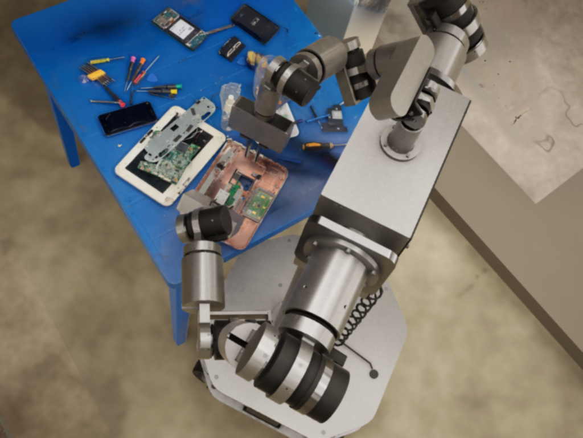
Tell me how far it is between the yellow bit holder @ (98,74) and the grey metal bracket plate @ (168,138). Roughly 0.3 m
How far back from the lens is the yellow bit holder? Roughly 2.0 m
